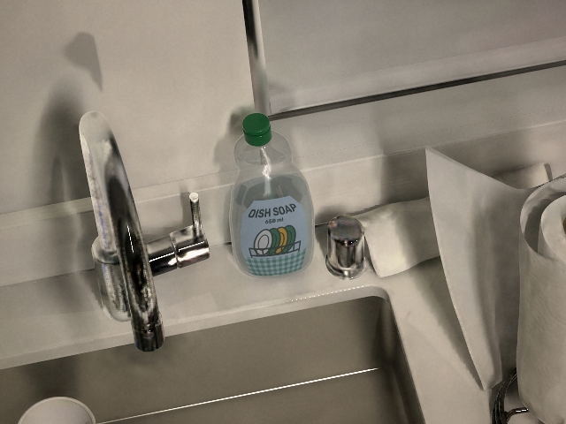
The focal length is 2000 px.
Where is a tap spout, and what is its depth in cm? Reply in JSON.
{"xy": [108, 195], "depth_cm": 186.5}
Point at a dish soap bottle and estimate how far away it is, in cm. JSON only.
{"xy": [271, 196], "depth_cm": 215.6}
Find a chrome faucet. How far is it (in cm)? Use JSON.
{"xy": [194, 251], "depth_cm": 219.1}
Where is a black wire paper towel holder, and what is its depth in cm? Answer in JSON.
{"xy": [499, 403], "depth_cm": 209.1}
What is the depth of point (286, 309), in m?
2.236
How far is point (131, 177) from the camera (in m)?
2.203
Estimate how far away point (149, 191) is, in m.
2.212
